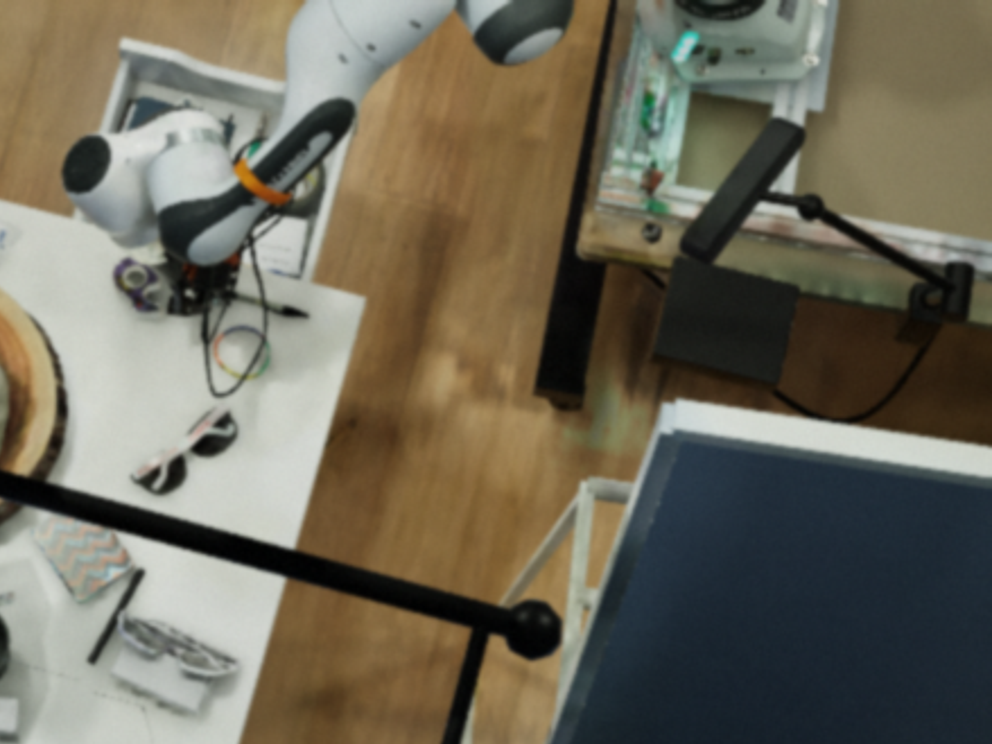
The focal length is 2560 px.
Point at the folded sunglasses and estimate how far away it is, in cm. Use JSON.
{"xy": [163, 478], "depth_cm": 299.9}
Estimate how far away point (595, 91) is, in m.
3.810
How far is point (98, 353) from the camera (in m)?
3.066
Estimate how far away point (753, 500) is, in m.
2.214
